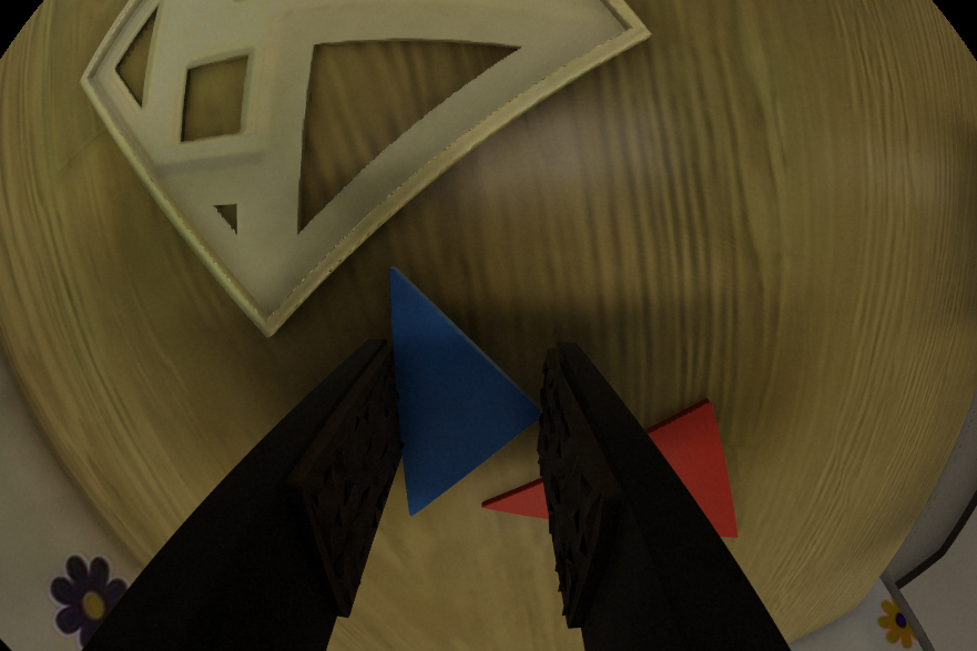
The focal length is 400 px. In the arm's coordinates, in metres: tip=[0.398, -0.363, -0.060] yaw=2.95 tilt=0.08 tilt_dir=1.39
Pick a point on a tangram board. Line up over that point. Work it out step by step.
Tangram board: at (572, 18)
Spot straight below the gripper: (476, 345)
Offset right in the image ≈ 0.022 m
Offset up in the image ≈ 0.087 m
Image right, in the arm's axes = (cos(yaw), sin(yaw)) = (cos(2.95), sin(2.95)) = (-0.982, 0.190)
Image up, in the arm's axes = (-sin(yaw), cos(yaw)) = (-0.190, -0.982)
Move = offset right × image right + offset up × image up = 0.022 × (-0.982, 0.190) + 0.087 × (-0.190, -0.982) = (-0.038, -0.081) m
Goal = tip + move = (0.398, -0.363) + (-0.038, -0.081) = (0.360, -0.444) m
Length of the move = √((-0.038)² + (-0.081)²) = 0.089 m
Lined up already (within 0.02 m)? 0.089 ≥ 0.02, so no
